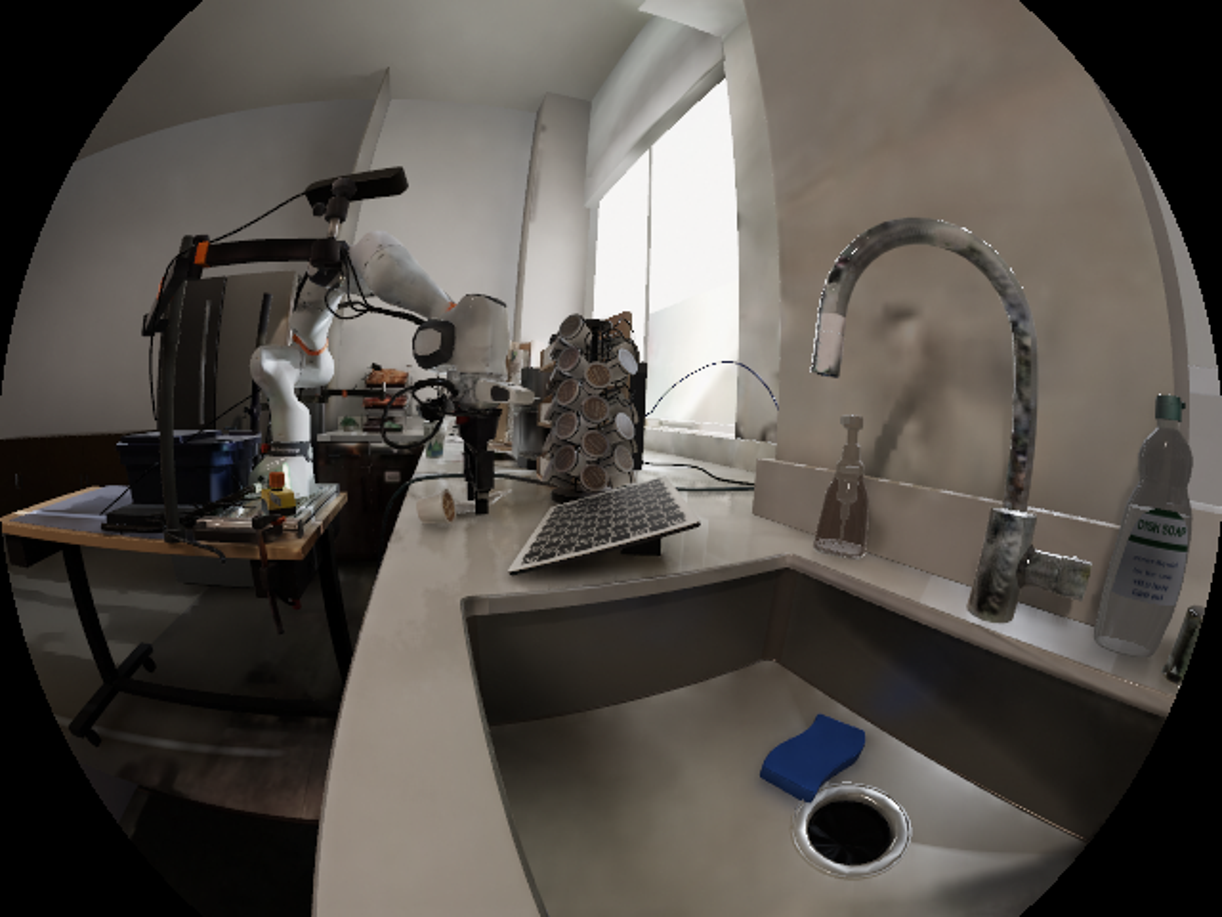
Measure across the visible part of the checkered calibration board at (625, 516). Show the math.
Actual size ≈ 20.0 cm
Endpoints: (525, 544), (685, 500)
Size in pixels = √((685 − 525)² + (544 − 500)²) = 166 px
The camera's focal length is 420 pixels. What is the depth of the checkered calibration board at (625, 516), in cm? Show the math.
Depth = focal length × actual size / size in pixels = 420 × 20.0 / 166 = 50.6 cm
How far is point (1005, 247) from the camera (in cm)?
29.6
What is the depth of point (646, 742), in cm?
37.6
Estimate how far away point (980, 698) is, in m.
0.25
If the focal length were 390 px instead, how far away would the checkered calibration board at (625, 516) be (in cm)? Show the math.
Depth = focal length × actual size / size in pixels = 390 × 20.0 / 166 = 47.0 cm
